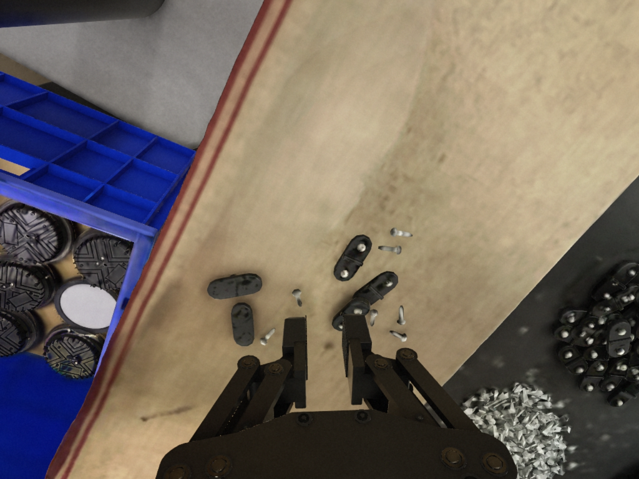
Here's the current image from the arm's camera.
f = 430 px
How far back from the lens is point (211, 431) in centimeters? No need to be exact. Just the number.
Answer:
12
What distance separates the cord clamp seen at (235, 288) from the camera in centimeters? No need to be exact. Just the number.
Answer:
19
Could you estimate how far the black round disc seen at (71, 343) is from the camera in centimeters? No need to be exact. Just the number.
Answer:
92
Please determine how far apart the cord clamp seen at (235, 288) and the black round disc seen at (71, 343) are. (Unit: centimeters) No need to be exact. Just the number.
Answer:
91
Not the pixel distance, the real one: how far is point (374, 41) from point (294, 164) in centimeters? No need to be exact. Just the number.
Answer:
5
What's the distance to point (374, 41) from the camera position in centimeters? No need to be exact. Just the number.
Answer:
15
